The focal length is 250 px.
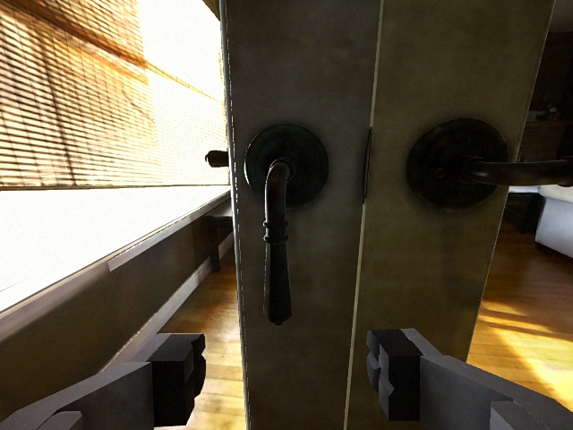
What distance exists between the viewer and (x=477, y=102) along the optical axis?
17.7cm

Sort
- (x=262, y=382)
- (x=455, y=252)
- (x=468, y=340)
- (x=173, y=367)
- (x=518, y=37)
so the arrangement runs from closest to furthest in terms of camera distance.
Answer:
1. (x=173, y=367)
2. (x=518, y=37)
3. (x=455, y=252)
4. (x=468, y=340)
5. (x=262, y=382)

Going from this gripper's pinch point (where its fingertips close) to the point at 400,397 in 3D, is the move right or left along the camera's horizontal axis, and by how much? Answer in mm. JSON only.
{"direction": "right", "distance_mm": 30}

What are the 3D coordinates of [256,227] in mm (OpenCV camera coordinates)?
(-27, 11, 226)

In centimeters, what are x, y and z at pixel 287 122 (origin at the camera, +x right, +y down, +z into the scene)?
(0.1, -7.3, 19.7)

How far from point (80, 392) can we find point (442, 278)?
0.794 feet

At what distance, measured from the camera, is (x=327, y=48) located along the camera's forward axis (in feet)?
0.589

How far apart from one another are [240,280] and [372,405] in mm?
192

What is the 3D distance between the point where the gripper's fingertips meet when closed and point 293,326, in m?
0.178

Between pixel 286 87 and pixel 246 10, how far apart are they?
0.192ft

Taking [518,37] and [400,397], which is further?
[518,37]

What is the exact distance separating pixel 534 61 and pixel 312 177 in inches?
6.50

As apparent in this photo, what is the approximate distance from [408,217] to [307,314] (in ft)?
0.426

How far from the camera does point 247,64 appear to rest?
19.0 cm

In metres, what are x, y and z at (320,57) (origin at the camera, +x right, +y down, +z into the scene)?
(0.025, -0.113, 0.182)

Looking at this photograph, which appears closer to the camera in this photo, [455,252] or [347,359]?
[455,252]

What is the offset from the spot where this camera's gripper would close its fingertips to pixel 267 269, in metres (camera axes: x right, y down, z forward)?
(-0.013, -0.009, 0.084)

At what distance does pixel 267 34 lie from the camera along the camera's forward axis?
0.598ft

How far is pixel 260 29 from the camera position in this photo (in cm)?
18.2

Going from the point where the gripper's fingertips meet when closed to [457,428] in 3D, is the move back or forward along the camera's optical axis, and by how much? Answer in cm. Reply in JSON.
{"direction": "back", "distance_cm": 2.6}

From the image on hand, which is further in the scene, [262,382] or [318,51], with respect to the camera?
[262,382]

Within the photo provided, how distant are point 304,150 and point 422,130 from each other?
8.8cm

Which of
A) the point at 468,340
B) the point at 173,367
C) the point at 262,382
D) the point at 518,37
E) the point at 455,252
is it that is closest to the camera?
the point at 173,367

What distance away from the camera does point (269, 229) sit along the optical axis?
0.160m

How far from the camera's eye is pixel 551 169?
0.427 ft

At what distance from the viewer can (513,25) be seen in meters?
0.163

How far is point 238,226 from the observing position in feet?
0.748
